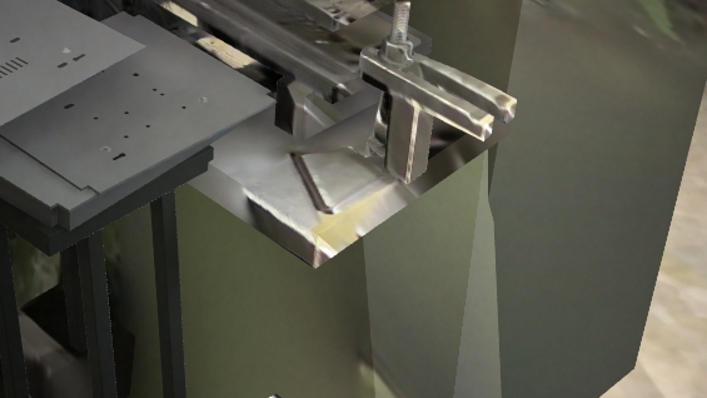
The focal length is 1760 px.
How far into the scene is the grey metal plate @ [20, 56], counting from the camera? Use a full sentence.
From the viewpoint of this photo, the grey metal plate @ [20, 56] is 195 centimetres away.
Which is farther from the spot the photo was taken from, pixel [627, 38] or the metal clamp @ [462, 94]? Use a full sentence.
Between pixel [627, 38] and the metal clamp @ [462, 94], the greater distance from the camera belongs to pixel [627, 38].
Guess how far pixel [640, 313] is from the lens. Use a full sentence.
Pixel [640, 313] appears at a camera distance of 282 centimetres.
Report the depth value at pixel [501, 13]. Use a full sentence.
The z-distance from the camera to pixel [501, 13] is 207 centimetres.
